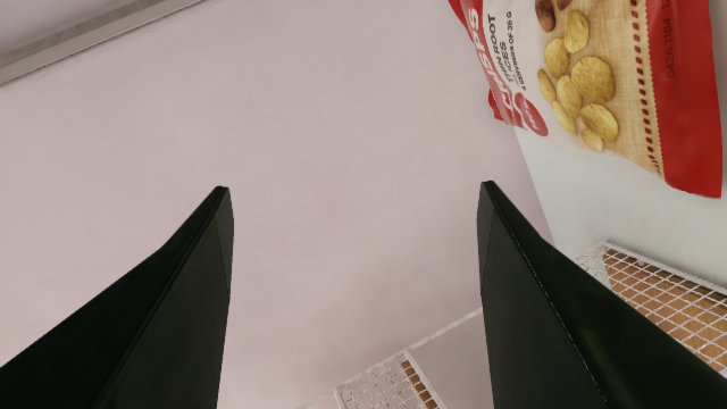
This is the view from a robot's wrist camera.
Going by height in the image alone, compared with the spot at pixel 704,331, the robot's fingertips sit higher.
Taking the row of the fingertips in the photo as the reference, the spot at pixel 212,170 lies above it.
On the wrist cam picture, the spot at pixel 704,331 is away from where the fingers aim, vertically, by 23.4 cm down.
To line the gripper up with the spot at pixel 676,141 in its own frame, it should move 21.1 cm right and 6.3 cm down.
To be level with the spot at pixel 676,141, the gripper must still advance 20.2 cm.
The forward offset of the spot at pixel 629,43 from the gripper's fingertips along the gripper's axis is 21.5 cm.
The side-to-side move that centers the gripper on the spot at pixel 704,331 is 28.8 cm right.
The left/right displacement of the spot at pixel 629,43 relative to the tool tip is 17.0 cm right.
